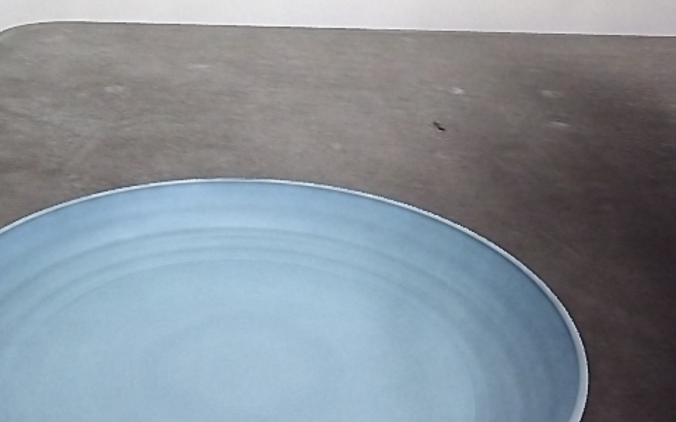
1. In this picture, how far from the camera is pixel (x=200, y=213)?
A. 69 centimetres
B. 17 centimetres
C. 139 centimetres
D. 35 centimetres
D.
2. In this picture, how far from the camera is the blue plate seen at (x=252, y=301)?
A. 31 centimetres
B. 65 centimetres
A.
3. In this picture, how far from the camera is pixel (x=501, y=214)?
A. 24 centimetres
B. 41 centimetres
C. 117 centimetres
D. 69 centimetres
B.
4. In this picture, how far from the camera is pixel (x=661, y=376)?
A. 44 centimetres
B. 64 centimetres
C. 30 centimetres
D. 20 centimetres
C.
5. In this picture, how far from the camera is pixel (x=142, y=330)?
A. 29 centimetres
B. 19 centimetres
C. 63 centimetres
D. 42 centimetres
A.
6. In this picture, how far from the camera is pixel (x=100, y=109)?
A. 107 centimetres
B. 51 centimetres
B.
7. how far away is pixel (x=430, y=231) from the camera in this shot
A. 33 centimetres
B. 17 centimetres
A.
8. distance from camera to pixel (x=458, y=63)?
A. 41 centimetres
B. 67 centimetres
B.
